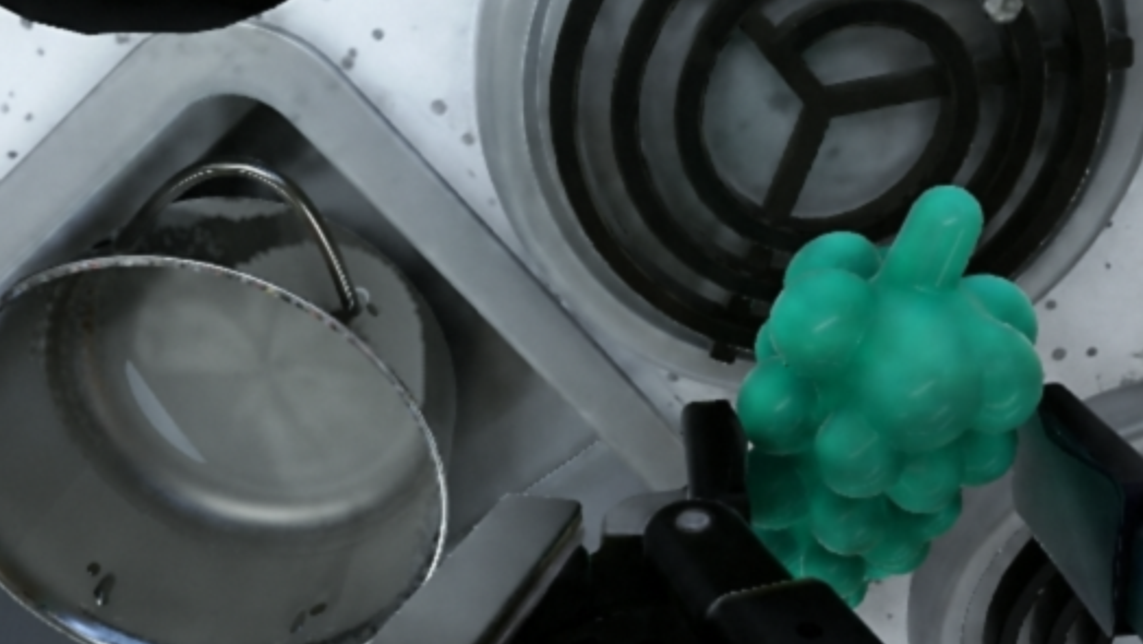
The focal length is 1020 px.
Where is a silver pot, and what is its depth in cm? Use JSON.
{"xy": [90, 544], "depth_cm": 29.7}
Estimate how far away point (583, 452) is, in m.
0.324
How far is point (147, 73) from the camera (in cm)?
20.1
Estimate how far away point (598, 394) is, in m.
0.235
